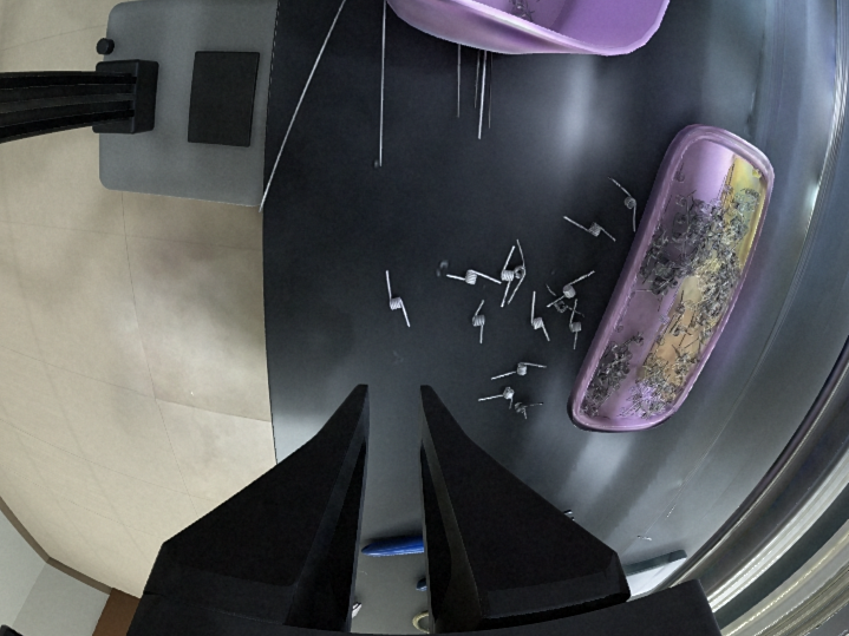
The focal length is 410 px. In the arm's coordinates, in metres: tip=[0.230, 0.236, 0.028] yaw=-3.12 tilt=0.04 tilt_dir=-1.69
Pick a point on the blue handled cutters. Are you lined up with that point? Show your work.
Blue handled cutters: at (372, 550)
Where the gripper would land: (395, 323)
Gap right in the image: about -0.012 m
Gap up in the image: about -0.160 m
Image right, in the arm's axes = (cos(yaw), sin(yaw)) = (cos(-3.12), sin(-3.12)) = (-1.000, -0.022)
Image up, in the arm's axes = (-sin(yaw), cos(yaw)) = (0.022, -1.000)
Move = gap right * image right + gap up * image up = -0.012 * (-1.000, -0.022) + (-0.160) * (0.022, -1.000) = (0.008, 0.160) m
Target = tip + move = (0.230, 0.236) + (0.008, 0.160) = (0.238, 0.396) m
Distance to move = sqrt(0.008^2 + 0.160^2) = 0.160 m
Lined up (within 0.02 m)? 0.160 >= 0.02, so no
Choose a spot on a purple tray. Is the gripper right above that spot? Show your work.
Purple tray: at (716, 247)
Where the gripper would land: (395, 323)
Gap right in the image: about 0.135 m
Gap up in the image: about 0.035 m
Image right, in the arm's axes = (cos(yaw), sin(yaw)) = (cos(-3.12), sin(-3.12)) = (-1.000, -0.022)
Image up, in the arm's axes = (-sin(yaw), cos(yaw)) = (0.022, -1.000)
Move = gap right * image right + gap up * image up = 0.135 * (-1.000, -0.022) + 0.035 * (0.022, -1.000) = (-0.134, -0.038) m
Target = tip + move = (0.230, 0.236) + (-0.134, -0.038) = (0.096, 0.198) m
Distance to move = sqrt((-0.134)^2 + (-0.038)^2) = 0.139 m
Lined up (within 0.02 m)? 0.139 >= 0.02, so no
